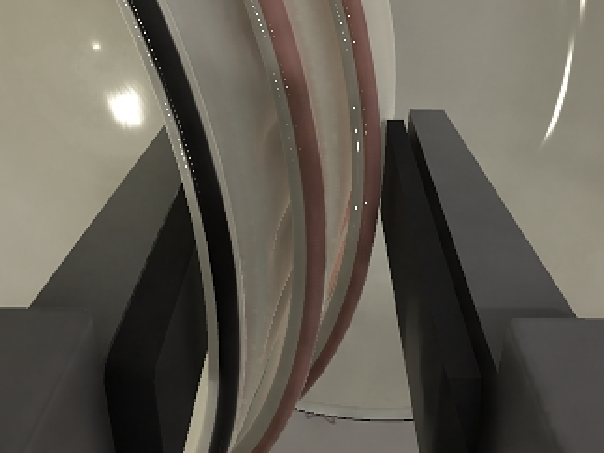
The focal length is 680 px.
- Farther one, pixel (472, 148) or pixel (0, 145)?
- Pixel (472, 148)
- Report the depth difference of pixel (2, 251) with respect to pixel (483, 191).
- Roughly 0.073 m
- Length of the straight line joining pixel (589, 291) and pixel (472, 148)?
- Roughly 0.042 m
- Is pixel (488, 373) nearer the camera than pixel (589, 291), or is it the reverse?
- Pixel (488, 373)
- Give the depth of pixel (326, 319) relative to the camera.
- Roughly 0.082 m
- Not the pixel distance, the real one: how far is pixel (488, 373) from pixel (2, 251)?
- Roughly 0.116 m
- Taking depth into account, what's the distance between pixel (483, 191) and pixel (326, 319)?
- Roughly 0.029 m
